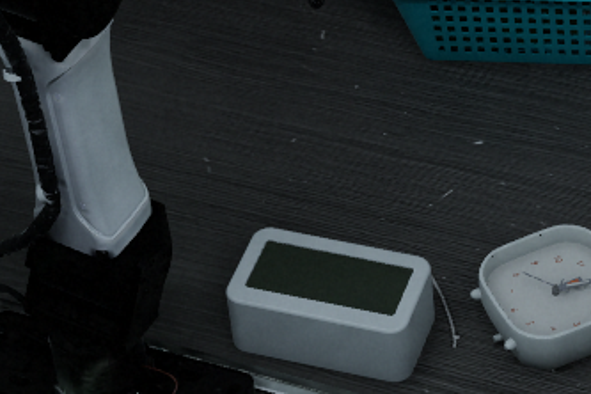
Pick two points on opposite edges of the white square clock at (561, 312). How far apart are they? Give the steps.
Actual size ≈ 9.9 cm
Opposite edges: (527, 236), (582, 358)
Apparent size = √((582 − 527)² + (358 − 236)²) = 134 px
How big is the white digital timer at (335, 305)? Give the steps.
Actual size ≈ 14.4 cm
Opposite edges: (229, 284), (431, 324)
Apparent size = √((431 − 229)² + (324 − 284)²) = 206 px
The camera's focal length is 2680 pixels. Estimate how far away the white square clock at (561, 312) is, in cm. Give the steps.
Distance = focal length × actual size / apparent size = 2680 × 9.9 / 134 = 198.0 cm
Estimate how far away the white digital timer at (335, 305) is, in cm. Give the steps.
Distance = focal length × actual size / apparent size = 2680 × 14.4 / 206 = 187.3 cm
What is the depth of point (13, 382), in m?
1.868
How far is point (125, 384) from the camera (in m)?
1.828
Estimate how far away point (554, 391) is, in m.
1.859
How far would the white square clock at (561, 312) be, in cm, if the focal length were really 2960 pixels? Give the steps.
Distance = focal length × actual size / apparent size = 2960 × 9.9 / 134 = 218.7 cm
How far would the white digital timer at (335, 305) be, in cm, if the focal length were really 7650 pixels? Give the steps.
Distance = focal length × actual size / apparent size = 7650 × 14.4 / 206 = 534.8 cm
